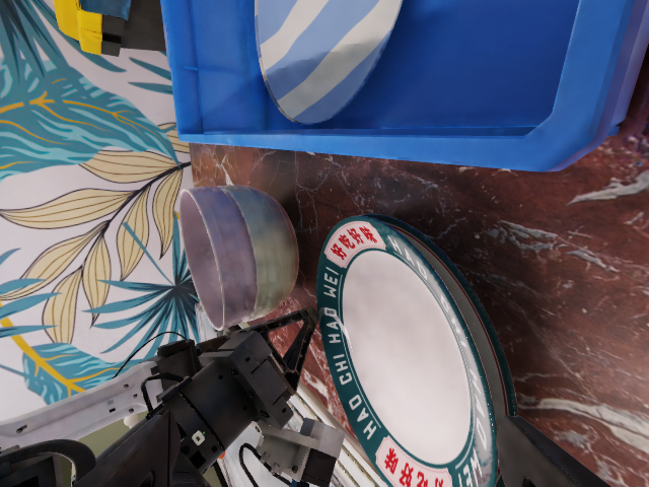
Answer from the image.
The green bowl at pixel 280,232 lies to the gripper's left.
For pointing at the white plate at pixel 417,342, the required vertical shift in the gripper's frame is down.
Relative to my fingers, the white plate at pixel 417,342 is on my right.
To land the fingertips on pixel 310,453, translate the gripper 1 in to the left, 7 in down and 4 in forward.
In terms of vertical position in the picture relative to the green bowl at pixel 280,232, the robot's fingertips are further down.
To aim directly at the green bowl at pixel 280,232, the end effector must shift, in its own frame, down.
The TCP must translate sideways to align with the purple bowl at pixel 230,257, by 4 in to the left.
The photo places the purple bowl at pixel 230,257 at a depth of 11 in.
